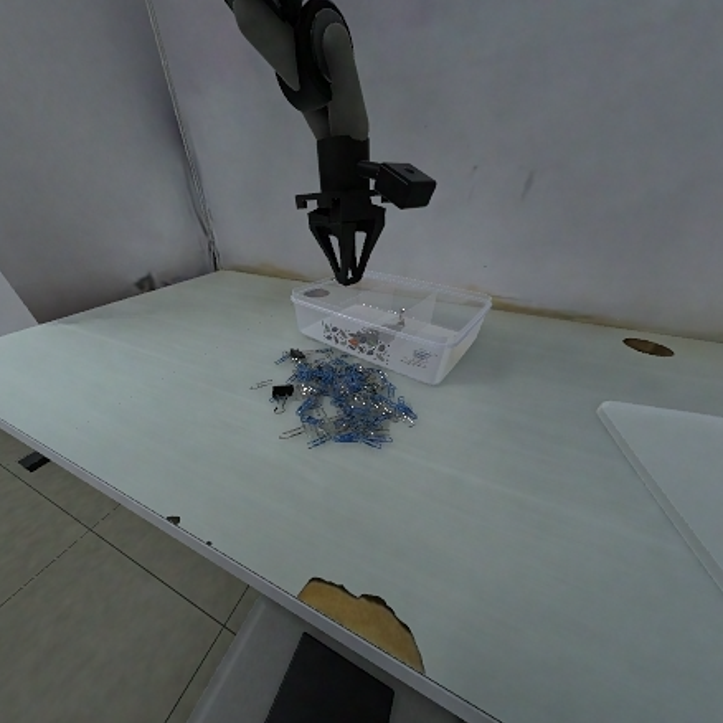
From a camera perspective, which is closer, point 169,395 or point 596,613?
point 596,613

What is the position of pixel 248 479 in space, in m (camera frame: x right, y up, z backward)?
(-0.105, -0.108, -0.226)

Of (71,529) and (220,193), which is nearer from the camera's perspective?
(220,193)

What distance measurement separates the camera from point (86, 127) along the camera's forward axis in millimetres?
490

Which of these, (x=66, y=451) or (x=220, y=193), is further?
(x=220, y=193)

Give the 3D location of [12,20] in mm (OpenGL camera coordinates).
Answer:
(-537, 516, -398)

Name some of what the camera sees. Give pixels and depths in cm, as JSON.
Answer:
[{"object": "clear plastic compartment container", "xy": [420, 352], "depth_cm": 34.1}]

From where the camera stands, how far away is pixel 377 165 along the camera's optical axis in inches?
10.65

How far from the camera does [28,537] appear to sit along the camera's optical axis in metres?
0.78

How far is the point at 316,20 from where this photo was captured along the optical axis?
8.59 inches

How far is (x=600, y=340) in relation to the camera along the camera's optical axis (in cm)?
50.0

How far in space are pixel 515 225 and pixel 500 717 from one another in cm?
62.4

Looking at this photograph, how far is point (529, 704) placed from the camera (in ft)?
0.43

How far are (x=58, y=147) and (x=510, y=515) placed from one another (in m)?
0.87

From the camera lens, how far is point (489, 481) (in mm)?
243

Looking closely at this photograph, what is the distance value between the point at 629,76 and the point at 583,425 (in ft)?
1.59

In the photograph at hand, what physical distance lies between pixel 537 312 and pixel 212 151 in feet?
2.79

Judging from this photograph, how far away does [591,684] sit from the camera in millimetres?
141
